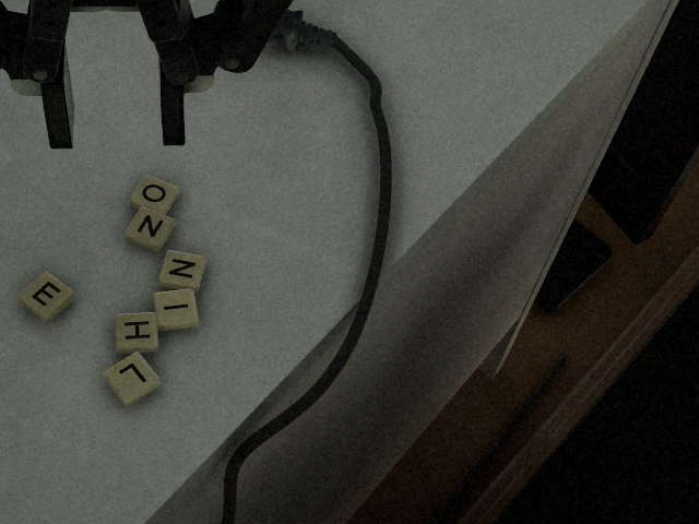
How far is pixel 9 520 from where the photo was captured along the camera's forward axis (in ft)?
1.543

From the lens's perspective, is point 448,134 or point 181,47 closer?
point 181,47

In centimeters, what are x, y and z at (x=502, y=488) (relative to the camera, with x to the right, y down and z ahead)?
(15.4, 22.8, 117.0)

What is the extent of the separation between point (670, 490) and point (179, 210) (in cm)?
80.7

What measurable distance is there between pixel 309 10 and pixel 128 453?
29.1 cm

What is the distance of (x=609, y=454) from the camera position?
4.013 ft

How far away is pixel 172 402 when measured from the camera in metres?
0.510

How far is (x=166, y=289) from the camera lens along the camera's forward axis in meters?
0.542

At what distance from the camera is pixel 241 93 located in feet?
2.024

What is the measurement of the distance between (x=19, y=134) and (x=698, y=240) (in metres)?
1.008

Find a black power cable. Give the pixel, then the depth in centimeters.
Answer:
(295,27), 62.5 centimeters

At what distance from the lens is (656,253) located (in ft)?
4.529

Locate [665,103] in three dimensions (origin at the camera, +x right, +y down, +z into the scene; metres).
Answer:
(0.326, -0.164, 1.198)

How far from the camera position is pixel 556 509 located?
1181 mm

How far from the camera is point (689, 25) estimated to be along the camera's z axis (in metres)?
1.127

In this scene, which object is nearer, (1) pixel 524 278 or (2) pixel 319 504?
(2) pixel 319 504

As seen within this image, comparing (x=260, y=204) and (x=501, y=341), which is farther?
(x=501, y=341)

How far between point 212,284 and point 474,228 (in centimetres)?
22.4
